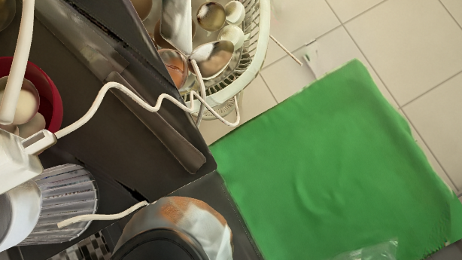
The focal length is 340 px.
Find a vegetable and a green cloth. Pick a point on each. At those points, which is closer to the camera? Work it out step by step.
Vegetable: at (206, 55), depth ≈ 52.6 cm
Green cloth: at (326, 221), depth ≈ 62.3 cm
Compare the depths: 52.6 < 62.3
Closer: vegetable
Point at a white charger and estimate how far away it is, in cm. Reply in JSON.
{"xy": [8, 157], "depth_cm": 21.7}
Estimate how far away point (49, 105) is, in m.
0.43
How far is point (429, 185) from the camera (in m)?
0.62
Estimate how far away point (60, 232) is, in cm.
35.3
